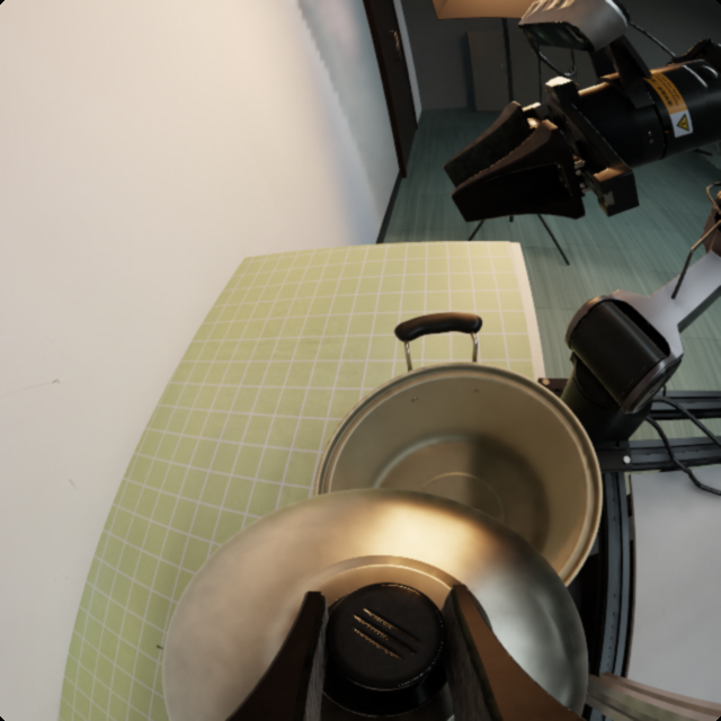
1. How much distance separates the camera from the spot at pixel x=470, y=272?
57.0 cm
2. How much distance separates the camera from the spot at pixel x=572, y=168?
13.3 cm
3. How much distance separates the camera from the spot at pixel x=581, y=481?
22.6 cm
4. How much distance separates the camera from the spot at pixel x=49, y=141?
27.0 cm
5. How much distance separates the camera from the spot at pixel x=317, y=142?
108.5 cm
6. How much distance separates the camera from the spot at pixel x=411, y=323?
31.3 cm
